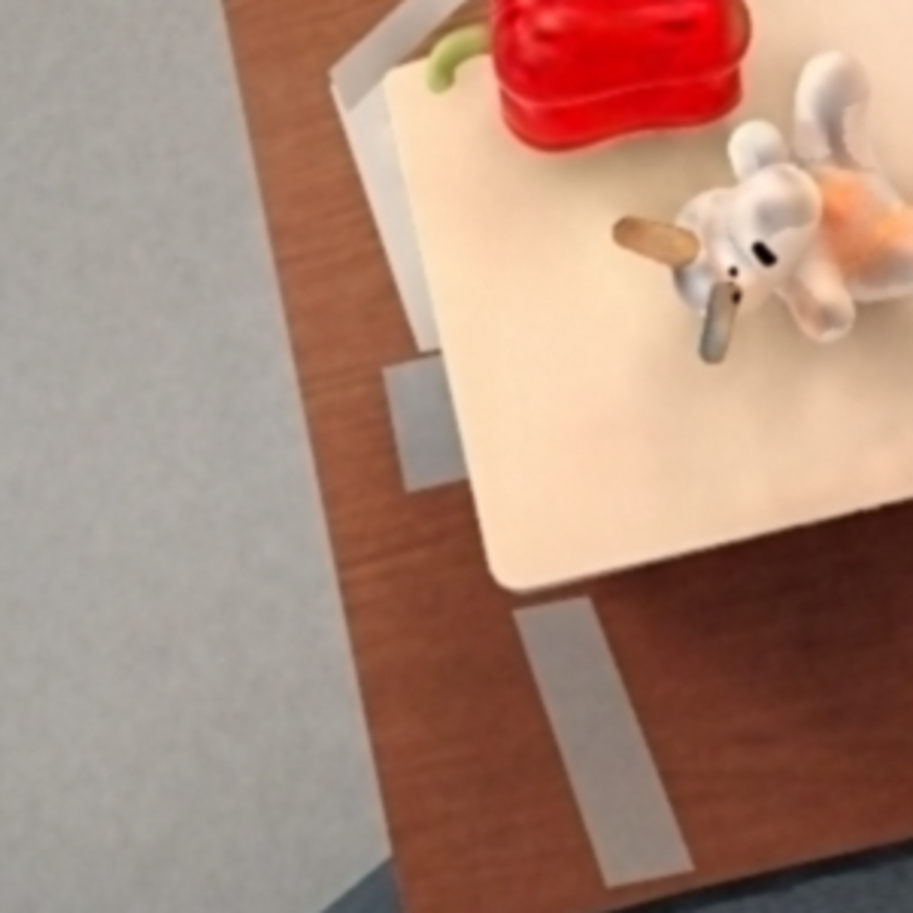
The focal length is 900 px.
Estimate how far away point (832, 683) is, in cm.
29.3
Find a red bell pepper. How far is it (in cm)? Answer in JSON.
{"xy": [608, 1], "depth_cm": 20.0}
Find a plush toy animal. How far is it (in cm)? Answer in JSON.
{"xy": [802, 219], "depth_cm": 17.9}
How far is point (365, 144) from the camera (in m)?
0.369
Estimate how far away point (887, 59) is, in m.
0.232
